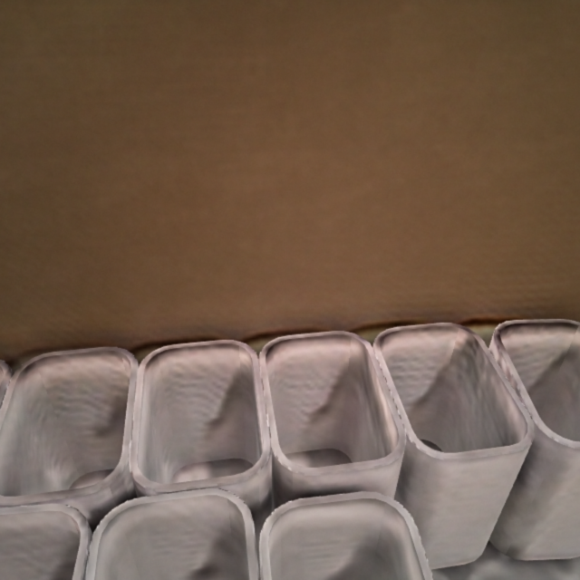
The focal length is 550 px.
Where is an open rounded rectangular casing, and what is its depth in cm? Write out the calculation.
Position in the image: (470, 438)
Edges: (444, 322), (478, 558)
Apparent size = sqrt((478 - 444)**2 + (558 - 322)**2) = 238 px
Physical size ~ 6.3 cm
Depth = focal length * physical size / apparent size = 550 * 6.3 / 238 = 14.6 cm
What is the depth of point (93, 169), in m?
0.120
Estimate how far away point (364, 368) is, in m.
0.146
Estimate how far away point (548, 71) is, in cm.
12.2
